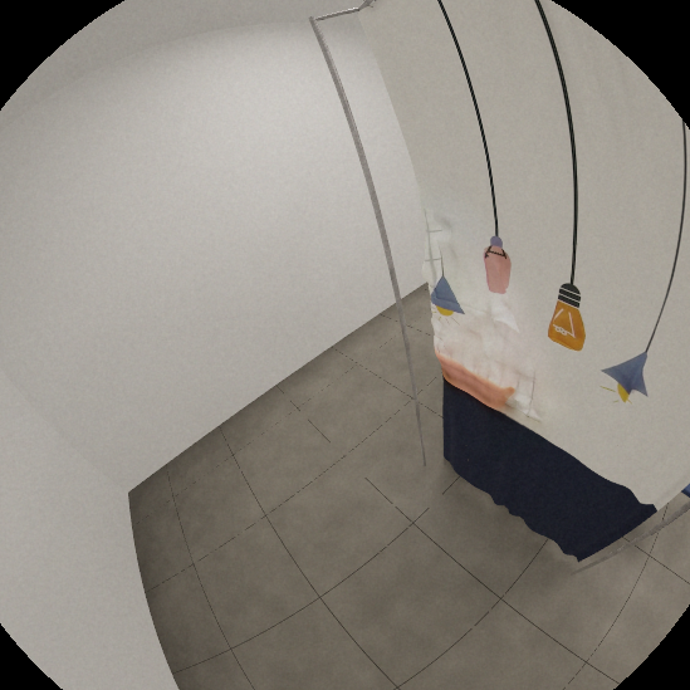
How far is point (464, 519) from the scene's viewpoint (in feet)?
3.831

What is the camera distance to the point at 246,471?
1757mm

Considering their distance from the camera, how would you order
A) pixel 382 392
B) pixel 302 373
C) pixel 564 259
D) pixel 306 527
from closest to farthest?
1. pixel 564 259
2. pixel 306 527
3. pixel 382 392
4. pixel 302 373

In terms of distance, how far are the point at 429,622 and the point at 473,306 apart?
1294 millimetres

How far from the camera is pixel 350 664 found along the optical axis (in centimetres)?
71.4

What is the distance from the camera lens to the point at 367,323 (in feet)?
9.072

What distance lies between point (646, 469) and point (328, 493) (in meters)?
1.498

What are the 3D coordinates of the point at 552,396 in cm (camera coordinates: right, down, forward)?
(55.4, 12.6, 63.5)

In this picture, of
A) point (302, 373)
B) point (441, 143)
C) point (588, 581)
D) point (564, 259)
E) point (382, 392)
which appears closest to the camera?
point (564, 259)

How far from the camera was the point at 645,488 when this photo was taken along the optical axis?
413 mm

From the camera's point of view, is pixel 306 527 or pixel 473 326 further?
pixel 306 527

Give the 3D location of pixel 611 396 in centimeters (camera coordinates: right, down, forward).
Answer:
(61.2, 10.2, 46.6)

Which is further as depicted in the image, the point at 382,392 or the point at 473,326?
the point at 382,392

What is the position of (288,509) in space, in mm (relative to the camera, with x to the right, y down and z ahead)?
(-324, 941, 1469)

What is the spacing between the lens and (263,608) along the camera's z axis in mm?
998

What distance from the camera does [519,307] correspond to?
619 mm

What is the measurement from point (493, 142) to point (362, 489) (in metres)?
1.596

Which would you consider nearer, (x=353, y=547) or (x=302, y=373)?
(x=353, y=547)

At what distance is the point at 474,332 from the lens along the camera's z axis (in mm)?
796

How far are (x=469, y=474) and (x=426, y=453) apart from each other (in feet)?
1.118

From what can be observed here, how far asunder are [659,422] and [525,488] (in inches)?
25.97

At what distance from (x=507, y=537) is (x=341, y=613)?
33.87 inches

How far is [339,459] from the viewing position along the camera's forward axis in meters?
1.671
